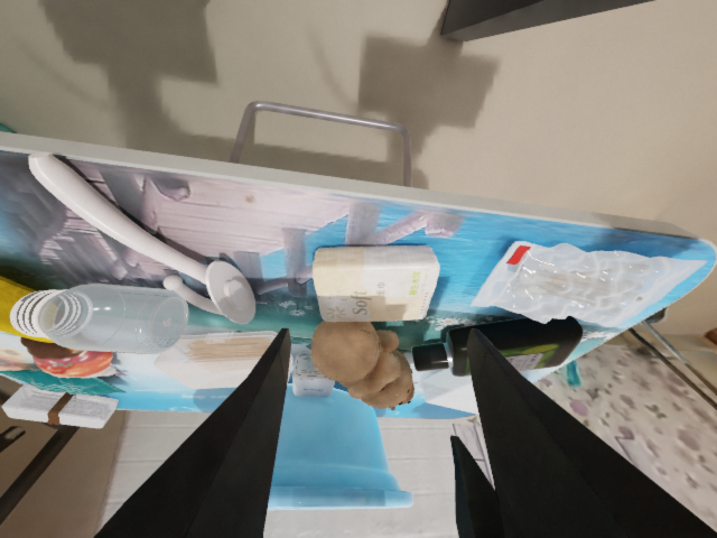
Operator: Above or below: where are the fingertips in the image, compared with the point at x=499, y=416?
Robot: Above.
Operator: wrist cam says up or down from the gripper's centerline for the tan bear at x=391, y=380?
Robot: Down.
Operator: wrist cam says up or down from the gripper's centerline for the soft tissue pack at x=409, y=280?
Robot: Up.
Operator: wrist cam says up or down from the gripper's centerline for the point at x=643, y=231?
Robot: Up.
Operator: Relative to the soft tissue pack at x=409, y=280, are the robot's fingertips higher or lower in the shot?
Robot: Lower.
